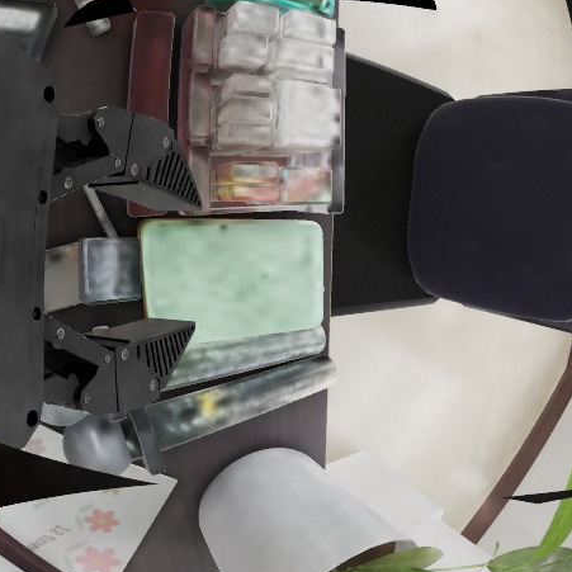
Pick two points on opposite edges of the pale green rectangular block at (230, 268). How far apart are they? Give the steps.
True span ~ 8.5 cm
Edges: (230, 219), (230, 338)
Span in the image = 338 - 219 = 119 px
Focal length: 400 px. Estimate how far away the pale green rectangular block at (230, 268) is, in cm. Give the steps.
Depth = focal length * true span / span in the image = 400 * 8.5 / 119 = 28.6 cm
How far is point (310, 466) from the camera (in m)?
0.350
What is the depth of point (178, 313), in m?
0.254
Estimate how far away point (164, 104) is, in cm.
22.6
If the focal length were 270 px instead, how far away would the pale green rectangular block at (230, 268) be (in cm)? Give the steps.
Depth = focal length * true span / span in the image = 270 * 8.5 / 119 = 19.3 cm
